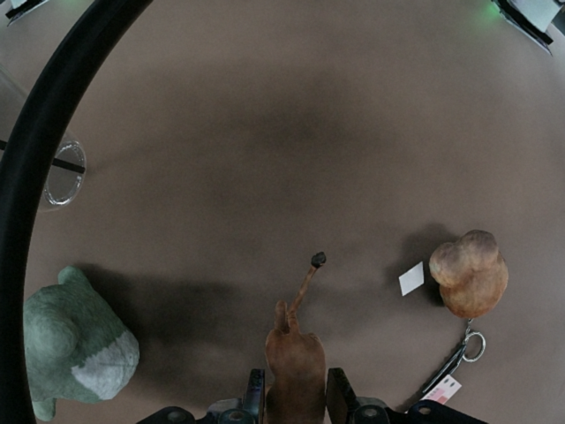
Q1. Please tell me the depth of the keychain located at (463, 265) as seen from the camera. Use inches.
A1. 4.8 inches

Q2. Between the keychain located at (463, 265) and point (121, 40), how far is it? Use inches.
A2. 13.9 inches

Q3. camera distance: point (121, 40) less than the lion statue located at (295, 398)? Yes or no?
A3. no

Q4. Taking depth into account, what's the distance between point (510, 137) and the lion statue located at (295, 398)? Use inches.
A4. 12.1 inches

